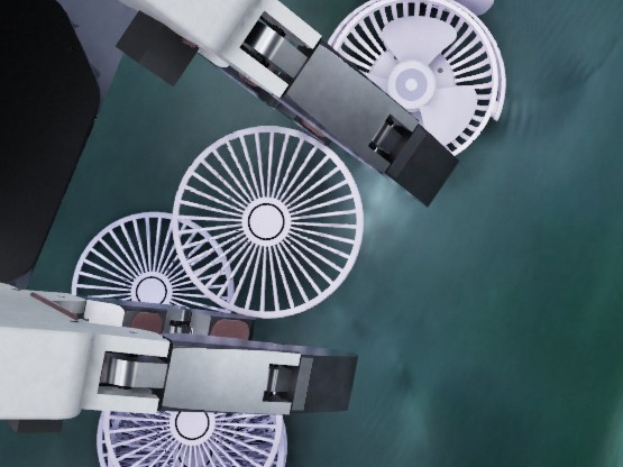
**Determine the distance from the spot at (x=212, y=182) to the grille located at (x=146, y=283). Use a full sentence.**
The spot at (x=212, y=182) and the grille located at (x=146, y=283) are 10.4cm apart.

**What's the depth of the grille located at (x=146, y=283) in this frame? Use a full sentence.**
Measured from the camera, the grille located at (x=146, y=283) is 66.7cm away.

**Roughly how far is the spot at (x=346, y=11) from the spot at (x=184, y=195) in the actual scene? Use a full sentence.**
The segment joining the spot at (x=346, y=11) and the spot at (x=184, y=195) has a length of 21.8cm.

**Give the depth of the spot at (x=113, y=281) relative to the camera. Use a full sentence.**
The z-distance from the camera to the spot at (x=113, y=281) is 67.0cm.

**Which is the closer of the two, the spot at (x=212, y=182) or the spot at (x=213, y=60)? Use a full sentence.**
Depth-wise, of the spot at (x=212, y=182) and the spot at (x=213, y=60), the nearer is the spot at (x=213, y=60).

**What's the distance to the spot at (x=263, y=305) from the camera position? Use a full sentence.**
Judging by eye, the spot at (x=263, y=305) is 55.4cm from the camera.

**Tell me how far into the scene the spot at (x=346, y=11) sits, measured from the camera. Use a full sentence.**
The estimated depth of the spot at (x=346, y=11) from the camera is 69.0cm.

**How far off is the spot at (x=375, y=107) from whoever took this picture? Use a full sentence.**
The spot at (x=375, y=107) sits 40.0cm from the camera.

